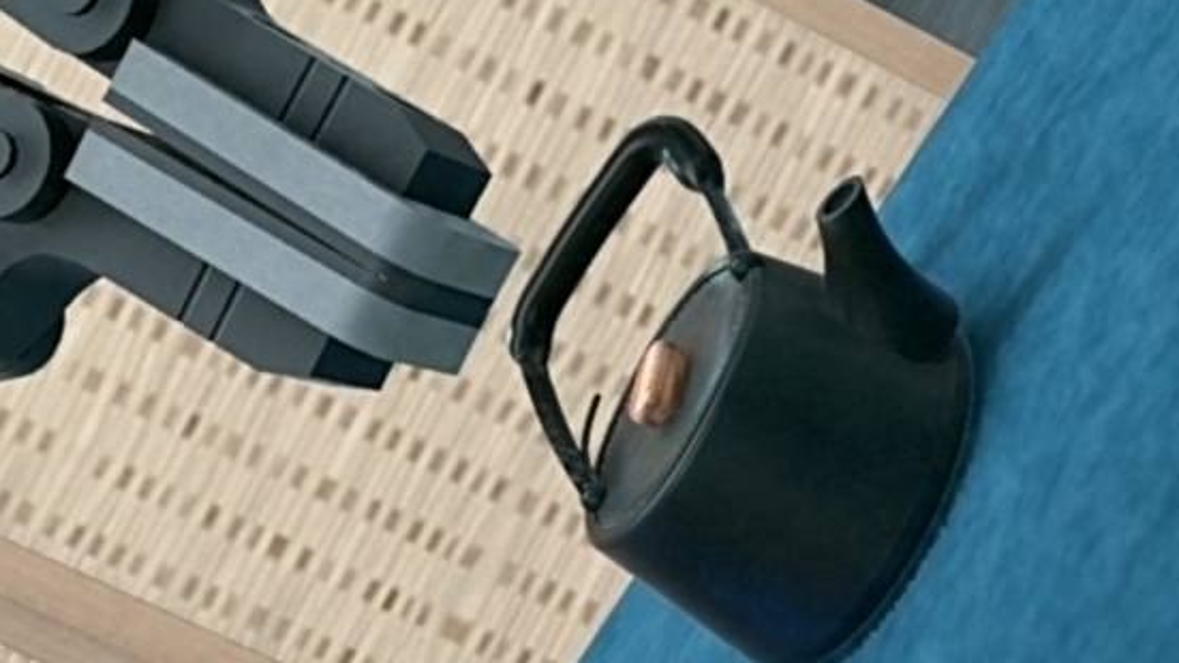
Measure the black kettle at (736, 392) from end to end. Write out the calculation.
True size ≈ 10.0 cm
Endpoints: (614, 564), (872, 203)
Size in the image = √((872 - 614)² + (564 - 203)²) = 444 px
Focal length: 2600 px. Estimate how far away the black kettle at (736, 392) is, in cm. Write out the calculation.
Distance = focal length × true size / size in the image = 2600 × 10.0 / 444 = 58.6 cm
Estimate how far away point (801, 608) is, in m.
0.58
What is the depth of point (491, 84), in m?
1.41
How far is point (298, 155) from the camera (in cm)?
23.5
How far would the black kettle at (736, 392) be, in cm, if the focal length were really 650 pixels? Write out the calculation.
Distance = focal length × true size / size in the image = 650 × 10.0 / 444 = 14.6 cm
